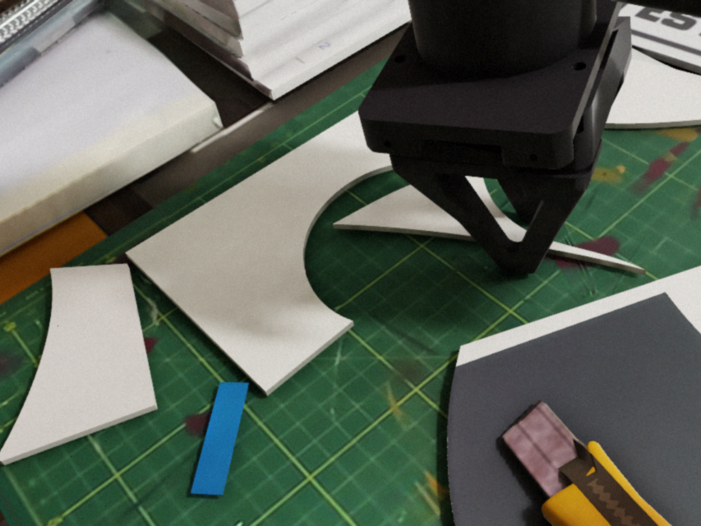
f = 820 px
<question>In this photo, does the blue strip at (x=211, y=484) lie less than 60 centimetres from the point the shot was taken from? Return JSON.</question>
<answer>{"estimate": true}</answer>
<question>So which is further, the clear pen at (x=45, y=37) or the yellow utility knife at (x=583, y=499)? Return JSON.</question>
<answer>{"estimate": "clear pen"}</answer>
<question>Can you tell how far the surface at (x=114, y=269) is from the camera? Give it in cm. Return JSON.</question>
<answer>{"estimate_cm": 35.2}</answer>
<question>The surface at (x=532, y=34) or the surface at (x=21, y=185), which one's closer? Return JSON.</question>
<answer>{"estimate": "surface at (x=532, y=34)"}</answer>
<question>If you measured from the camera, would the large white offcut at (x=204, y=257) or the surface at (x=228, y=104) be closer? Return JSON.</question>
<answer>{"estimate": "large white offcut at (x=204, y=257)"}</answer>
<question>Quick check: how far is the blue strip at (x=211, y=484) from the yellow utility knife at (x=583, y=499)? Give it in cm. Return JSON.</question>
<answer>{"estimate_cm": 12.3}</answer>
